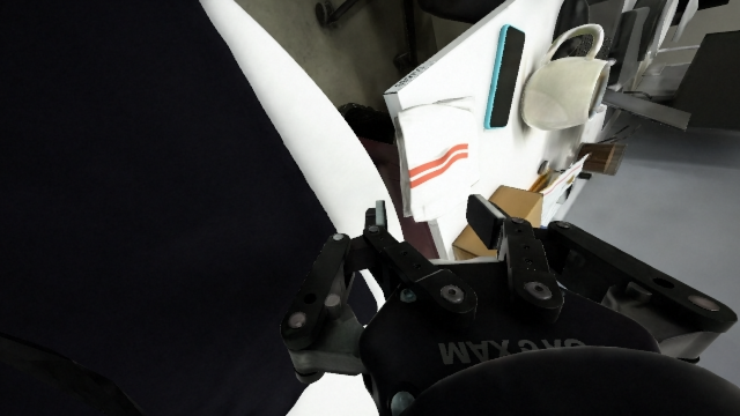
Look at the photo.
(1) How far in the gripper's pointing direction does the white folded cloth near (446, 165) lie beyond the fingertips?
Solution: 14.5 cm
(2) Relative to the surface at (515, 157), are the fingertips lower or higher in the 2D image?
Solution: lower
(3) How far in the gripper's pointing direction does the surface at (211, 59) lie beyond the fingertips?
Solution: 1.5 cm
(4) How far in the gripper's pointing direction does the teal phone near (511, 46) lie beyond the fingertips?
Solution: 26.4 cm
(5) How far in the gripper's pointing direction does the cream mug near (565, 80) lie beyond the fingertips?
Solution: 27.0 cm
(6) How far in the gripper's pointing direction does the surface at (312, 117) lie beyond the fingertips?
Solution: 6.0 cm
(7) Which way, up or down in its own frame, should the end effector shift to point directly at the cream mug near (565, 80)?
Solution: up
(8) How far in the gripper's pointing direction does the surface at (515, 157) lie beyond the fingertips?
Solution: 34.1 cm
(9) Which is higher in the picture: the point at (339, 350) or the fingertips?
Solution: the fingertips
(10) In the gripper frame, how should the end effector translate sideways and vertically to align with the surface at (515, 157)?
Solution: 27.3 cm to the right; 4.7 cm down
